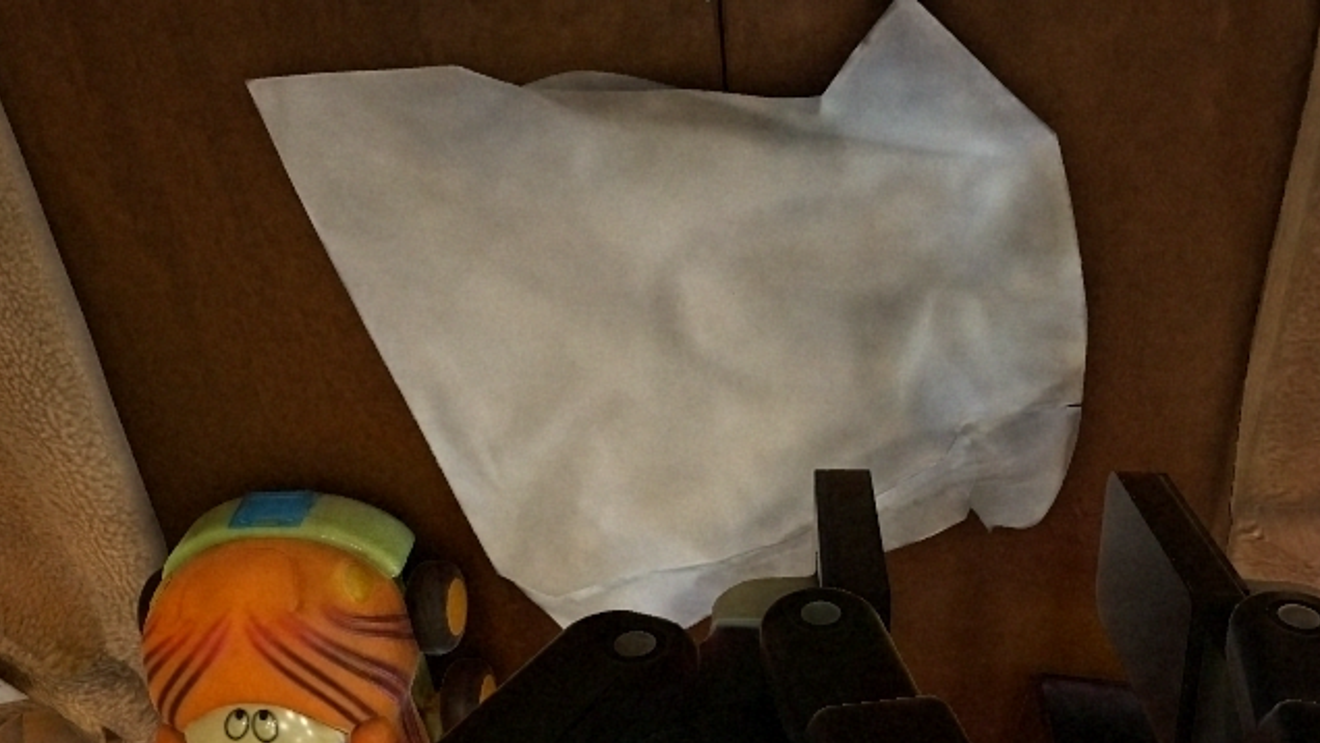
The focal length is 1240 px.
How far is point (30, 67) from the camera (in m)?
0.315
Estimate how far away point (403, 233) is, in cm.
33.0
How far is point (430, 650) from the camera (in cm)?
38.5
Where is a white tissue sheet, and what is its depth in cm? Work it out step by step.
Location: (596, 299)
Edges: (386, 363), (1082, 278)
Apparent size = √((1082 - 386)² + (363 - 278)²) = 701 px
Physical size ≈ 19.5 cm
Depth = focal length × physical size / apparent size = 1240 × 19.5 / 701 = 34.5 cm
